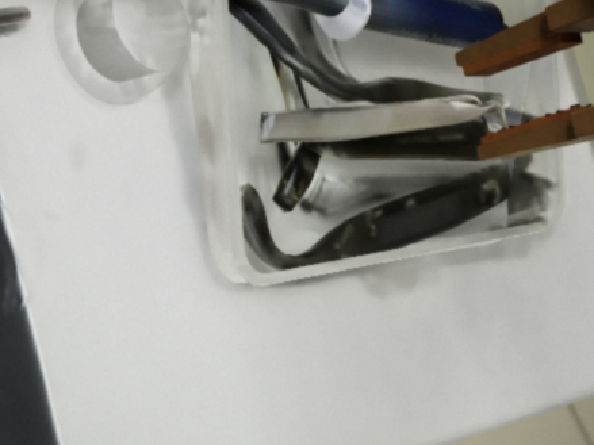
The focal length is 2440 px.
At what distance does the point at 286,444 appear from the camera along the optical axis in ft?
2.21

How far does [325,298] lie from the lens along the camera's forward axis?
0.70 meters

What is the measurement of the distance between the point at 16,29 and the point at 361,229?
132 millimetres

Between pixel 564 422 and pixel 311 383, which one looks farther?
pixel 564 422

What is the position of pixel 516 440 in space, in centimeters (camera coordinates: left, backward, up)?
(-19.9, -221.9, -19.8)

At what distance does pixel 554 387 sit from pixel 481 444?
140.7cm

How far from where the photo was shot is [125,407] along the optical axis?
0.63 metres

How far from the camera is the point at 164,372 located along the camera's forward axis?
64.4 cm

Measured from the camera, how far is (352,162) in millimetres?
726

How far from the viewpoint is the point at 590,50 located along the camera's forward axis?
8.168ft

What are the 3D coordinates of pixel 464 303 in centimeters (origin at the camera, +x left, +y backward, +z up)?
(-5.2, -75.4, -2.5)

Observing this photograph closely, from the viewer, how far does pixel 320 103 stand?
0.72 metres

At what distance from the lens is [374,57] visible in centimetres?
74.7

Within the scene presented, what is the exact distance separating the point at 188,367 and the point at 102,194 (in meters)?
0.05

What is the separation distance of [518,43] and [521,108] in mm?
93

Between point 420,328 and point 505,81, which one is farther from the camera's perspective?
point 505,81

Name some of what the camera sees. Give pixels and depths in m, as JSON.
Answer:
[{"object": "clear small cup", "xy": [125, 43], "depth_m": 0.659}]

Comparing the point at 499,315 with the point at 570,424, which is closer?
the point at 499,315
